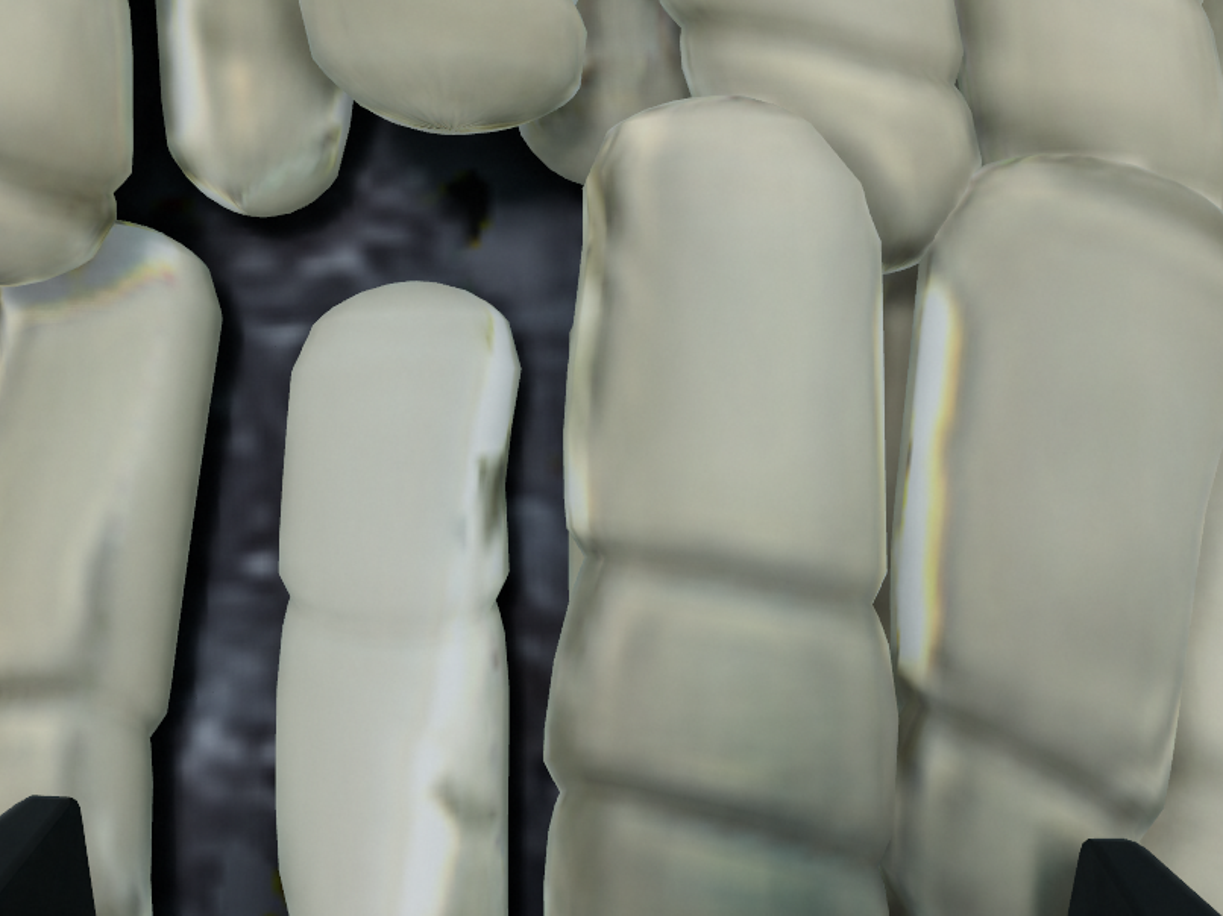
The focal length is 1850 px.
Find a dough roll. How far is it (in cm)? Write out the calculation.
Location: (675, 627)
Endpoints: (564, 505), (885, 505)
Size in pixels = 885 - 564 = 321 px
True size: about 2.2 cm
Depth = focal length * true size / size in pixels = 1850 * 2.2 / 321 = 12.7 cm
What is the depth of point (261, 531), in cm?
15.9
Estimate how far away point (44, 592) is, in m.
0.143
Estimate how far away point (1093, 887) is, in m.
0.102
